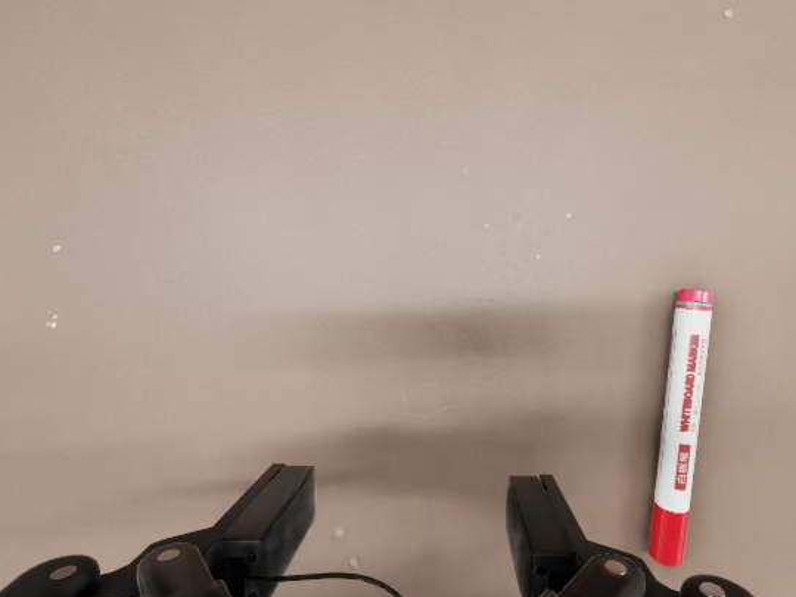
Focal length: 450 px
[request] How far does the camera sit from the whiteboard marker @ (678, 485)? (Unit: cm) No need to be exact.
[reply] The camera is 23 centimetres from the whiteboard marker @ (678, 485).
[request] Along whichever side is longest, how long is the whiteboard marker @ (678, 485)? (Unit: cm) No need to be exact.
[reply] Somewhere around 11 centimetres.
